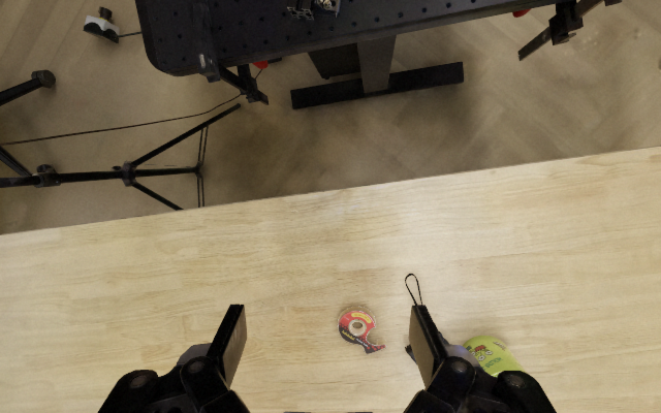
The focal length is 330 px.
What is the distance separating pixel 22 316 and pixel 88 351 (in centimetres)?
14.8

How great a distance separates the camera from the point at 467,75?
1113 mm

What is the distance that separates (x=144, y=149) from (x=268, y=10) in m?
1.061

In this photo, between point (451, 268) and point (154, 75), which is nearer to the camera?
point (451, 268)

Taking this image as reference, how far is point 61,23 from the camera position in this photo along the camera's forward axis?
1244 millimetres

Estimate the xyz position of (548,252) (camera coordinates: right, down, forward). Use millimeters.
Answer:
(341, 72, 508)

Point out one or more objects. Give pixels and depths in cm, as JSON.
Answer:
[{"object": "black white box", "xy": [92, 24], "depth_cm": 115.2}]

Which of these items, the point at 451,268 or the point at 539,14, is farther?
the point at 539,14

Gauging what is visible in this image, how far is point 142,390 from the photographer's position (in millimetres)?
112

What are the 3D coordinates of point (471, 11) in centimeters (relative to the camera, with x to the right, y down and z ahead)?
(17.9, -24.7, 41.4)

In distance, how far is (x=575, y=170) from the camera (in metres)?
0.488

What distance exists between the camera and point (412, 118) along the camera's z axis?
115.1 cm

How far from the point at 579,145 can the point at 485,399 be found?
129.4 cm

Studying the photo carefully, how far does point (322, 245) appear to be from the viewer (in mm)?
546

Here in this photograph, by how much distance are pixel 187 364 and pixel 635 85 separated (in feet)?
4.851

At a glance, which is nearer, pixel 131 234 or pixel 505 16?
pixel 131 234

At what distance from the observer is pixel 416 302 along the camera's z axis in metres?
0.541

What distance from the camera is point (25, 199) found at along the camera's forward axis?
4.470 ft
